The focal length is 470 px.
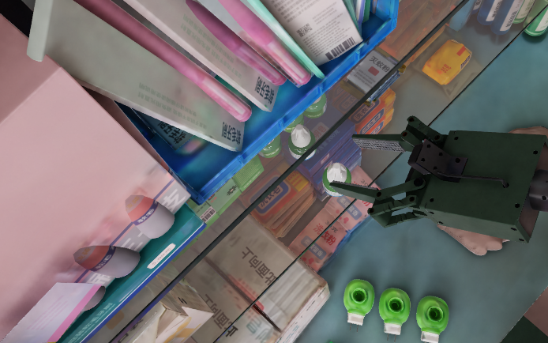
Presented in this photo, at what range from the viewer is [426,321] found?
2.697 feet

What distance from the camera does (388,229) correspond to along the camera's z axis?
3.012ft

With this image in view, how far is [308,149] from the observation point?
391 mm

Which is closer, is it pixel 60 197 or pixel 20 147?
pixel 20 147

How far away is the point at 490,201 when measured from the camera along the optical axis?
1.392ft

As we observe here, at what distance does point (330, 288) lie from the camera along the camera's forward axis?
89.6 centimetres

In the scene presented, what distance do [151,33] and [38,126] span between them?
91mm

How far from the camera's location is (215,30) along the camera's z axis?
0.961 ft

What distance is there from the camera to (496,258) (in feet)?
2.871

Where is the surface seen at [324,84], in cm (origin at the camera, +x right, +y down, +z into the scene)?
(4.3, -7.3, 39.9)

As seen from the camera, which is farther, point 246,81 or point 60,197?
point 246,81

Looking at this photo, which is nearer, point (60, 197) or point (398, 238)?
point (60, 197)

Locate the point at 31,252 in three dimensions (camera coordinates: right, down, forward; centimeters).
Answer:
(-12.5, 4.2, 24.5)

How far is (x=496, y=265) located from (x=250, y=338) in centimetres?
48.0

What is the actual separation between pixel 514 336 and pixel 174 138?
1.006m

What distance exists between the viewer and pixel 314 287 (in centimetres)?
73.2

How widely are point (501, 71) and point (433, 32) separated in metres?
0.676
